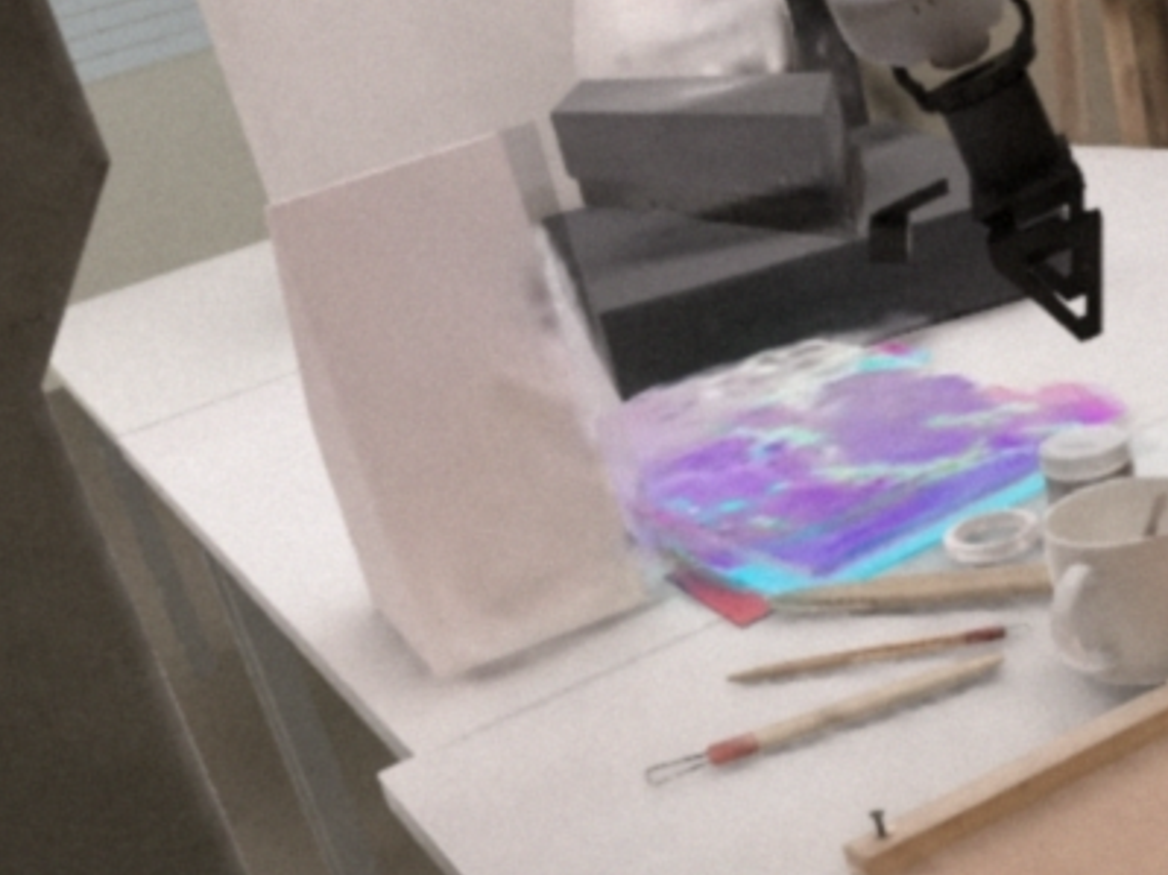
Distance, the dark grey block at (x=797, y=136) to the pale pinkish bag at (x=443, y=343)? 0.60 m
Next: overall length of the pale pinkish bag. 0.33 m
